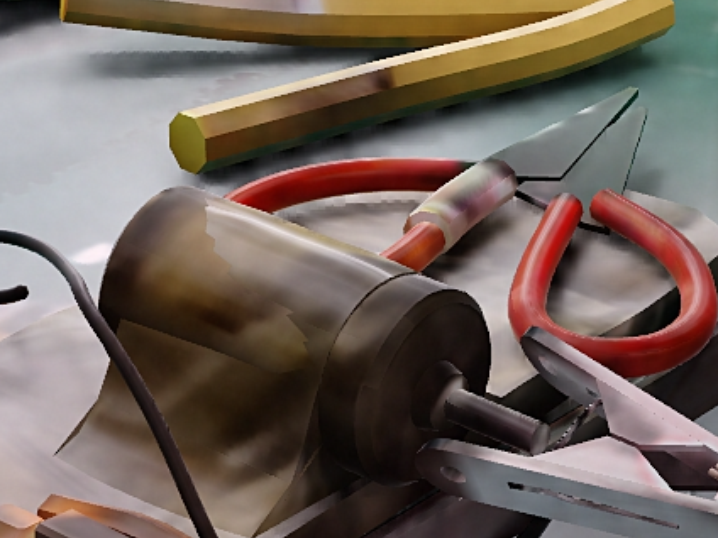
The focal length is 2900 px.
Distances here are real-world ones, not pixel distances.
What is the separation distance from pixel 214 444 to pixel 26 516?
4.0 cm

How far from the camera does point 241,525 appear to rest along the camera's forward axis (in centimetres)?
47.2

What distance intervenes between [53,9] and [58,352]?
8.51 inches

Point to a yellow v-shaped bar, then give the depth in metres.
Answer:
(530, 34), 0.685 metres

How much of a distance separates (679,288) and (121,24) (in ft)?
0.636

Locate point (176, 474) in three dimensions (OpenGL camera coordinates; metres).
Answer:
(-0.029, -0.033, -0.466)

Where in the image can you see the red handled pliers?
(561, 183)

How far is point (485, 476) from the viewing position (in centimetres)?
46.4

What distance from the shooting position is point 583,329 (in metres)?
0.548

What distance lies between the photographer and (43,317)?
56.4 cm

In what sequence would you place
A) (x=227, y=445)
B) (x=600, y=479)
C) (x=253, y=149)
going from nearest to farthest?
(x=600, y=479) → (x=227, y=445) → (x=253, y=149)

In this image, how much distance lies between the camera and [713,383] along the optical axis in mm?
573

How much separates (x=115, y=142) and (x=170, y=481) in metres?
0.179

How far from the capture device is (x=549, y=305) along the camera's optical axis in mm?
557

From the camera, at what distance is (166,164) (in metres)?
0.637

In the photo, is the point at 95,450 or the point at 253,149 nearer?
the point at 95,450

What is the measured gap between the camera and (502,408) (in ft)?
1.552

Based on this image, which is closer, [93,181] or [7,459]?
[7,459]

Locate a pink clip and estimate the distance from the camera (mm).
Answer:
(673, 452), 463 mm

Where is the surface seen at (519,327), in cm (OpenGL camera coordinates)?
(2.9, -1.1, -53.2)
